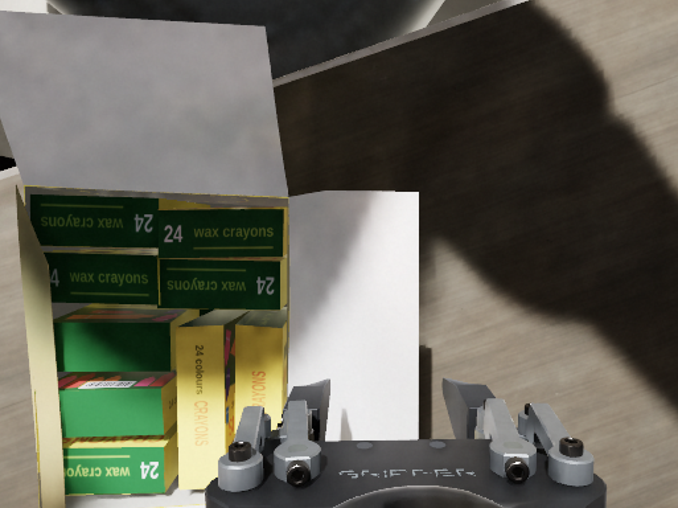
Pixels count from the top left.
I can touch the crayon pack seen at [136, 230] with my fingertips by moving 136 mm left, 71 mm up and 57 mm forward.
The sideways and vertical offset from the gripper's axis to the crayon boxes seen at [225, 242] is 86 mm left and 64 mm up.
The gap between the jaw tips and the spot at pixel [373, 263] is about 57 mm.
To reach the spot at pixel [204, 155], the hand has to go left.
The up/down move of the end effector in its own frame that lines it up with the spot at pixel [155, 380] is 18 mm down.
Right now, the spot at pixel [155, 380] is 153 mm from the gripper tips.
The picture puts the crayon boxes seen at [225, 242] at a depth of 279 mm.
